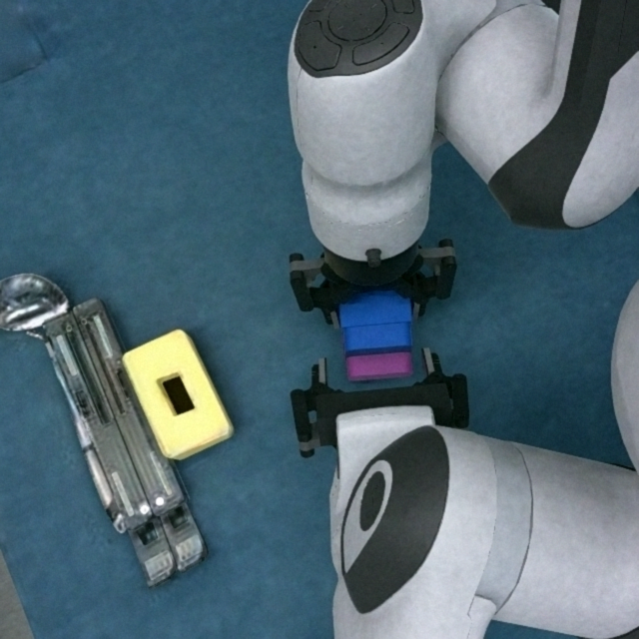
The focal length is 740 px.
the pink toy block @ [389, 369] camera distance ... 66.6 centimeters
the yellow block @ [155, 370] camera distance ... 69.7 centimeters
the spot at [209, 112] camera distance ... 79.6 centimeters
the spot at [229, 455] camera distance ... 70.9 centimeters
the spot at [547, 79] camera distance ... 39.8 centimeters
